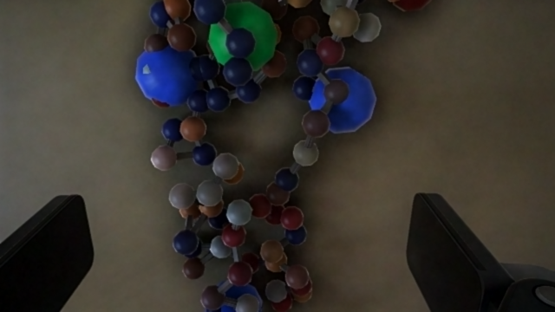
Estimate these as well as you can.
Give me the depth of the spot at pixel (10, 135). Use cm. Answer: 14.5 cm.
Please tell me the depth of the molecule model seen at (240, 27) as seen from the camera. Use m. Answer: It's about 0.111 m away.
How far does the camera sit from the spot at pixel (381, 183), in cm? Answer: Approximately 15.1 cm.
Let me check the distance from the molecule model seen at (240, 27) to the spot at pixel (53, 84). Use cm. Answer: roughly 7.5 cm
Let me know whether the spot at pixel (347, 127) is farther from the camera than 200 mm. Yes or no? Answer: No
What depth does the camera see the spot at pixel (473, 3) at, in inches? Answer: Roughly 5.1 in from the viewpoint.
